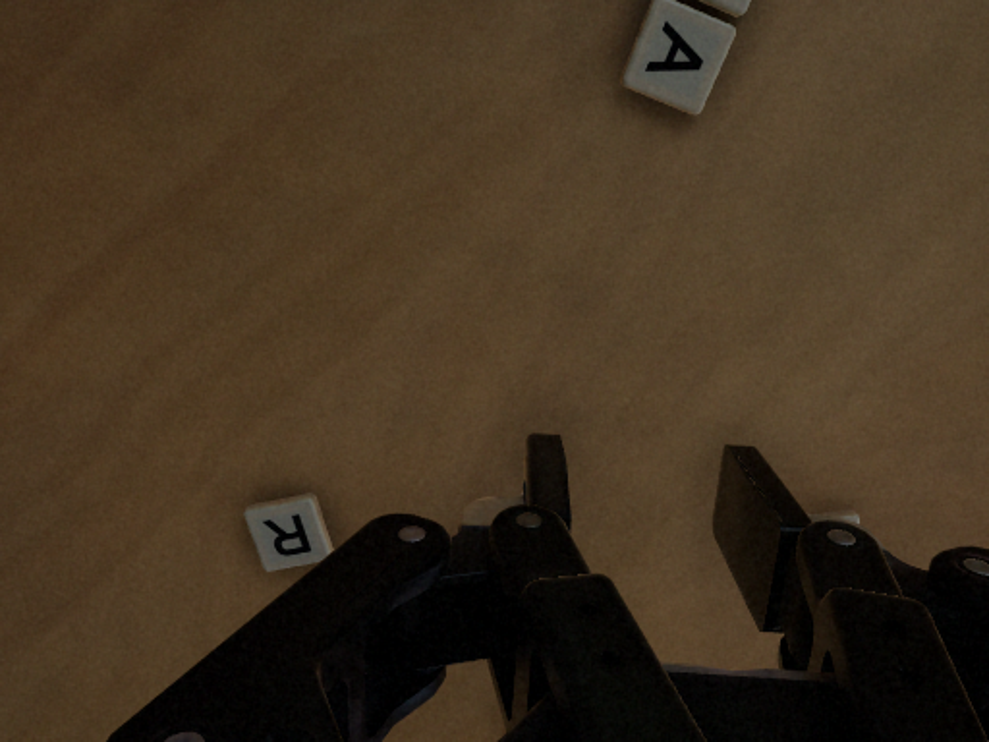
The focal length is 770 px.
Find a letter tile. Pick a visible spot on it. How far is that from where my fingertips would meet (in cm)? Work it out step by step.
Where the fingertips would meet: pixel (634, 476), depth ≈ 17.0 cm
Letter tile: pixel (677, 43), depth ≈ 16.1 cm
Ahead = object depth - fingertip depth = 16.1 - 17.0 = -0.9 cm
Right of the fingertips ≈ 0.7 cm
Down from the fingertips ≈ -9.1 cm
Straight-line distance = √(ahead² + right² + down²) = √((-0.9)² + 0.7² + (-9.1)²) = 9.2 cm
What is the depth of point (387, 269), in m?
0.181
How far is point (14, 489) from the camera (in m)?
0.200
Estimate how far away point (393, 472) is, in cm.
19.8
